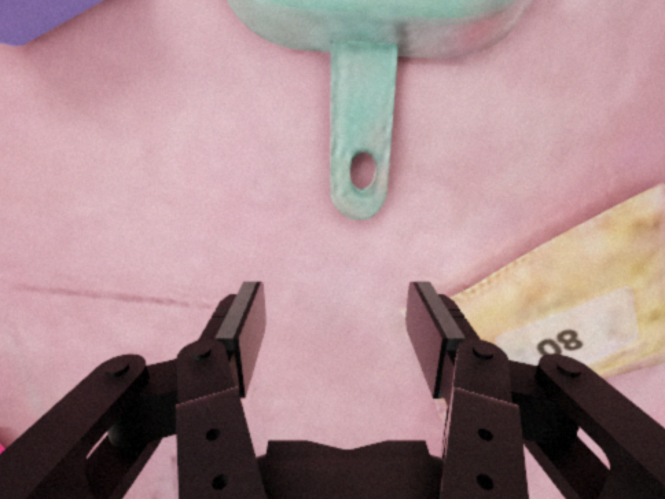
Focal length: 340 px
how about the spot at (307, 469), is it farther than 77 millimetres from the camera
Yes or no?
No.

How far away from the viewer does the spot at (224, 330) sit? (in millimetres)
98

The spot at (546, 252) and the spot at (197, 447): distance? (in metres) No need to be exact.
0.19

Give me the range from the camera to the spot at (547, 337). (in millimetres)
186

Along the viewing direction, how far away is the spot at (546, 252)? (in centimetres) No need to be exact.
18

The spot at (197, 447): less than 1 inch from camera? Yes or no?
No.

